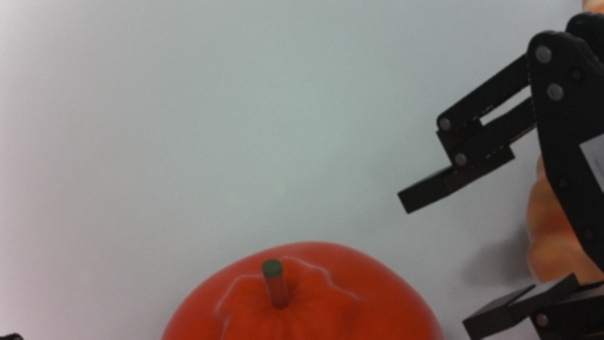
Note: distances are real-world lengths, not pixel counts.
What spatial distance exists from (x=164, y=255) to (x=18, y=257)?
0.049 m

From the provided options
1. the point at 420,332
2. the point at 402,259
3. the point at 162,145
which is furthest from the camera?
the point at 162,145

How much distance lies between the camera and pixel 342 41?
2.205 feet

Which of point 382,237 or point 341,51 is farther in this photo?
point 341,51

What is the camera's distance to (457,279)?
610mm

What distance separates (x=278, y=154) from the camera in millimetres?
648

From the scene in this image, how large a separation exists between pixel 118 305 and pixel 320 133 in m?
0.089

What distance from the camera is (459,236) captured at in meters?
0.619

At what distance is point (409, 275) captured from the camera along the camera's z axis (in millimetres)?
613

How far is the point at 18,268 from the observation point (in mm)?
637

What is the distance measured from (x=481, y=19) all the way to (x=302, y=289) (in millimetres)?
177

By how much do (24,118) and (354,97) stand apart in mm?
115

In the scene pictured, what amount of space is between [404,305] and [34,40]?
21.3 centimetres

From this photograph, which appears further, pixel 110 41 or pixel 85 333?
pixel 110 41

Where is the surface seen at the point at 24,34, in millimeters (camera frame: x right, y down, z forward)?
(-99, -48, 696)

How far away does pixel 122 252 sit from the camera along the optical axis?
2.083ft

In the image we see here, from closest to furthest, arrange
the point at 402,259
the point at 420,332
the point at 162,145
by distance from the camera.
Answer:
the point at 420,332, the point at 402,259, the point at 162,145

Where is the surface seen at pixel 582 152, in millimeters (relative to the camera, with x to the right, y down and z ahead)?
(72, -4, 504)

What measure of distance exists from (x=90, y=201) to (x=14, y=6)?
0.095 metres

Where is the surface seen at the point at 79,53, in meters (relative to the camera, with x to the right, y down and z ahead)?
(-0.078, -0.041, 0.687)

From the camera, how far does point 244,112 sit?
2.167ft

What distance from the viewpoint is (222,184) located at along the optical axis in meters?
0.645
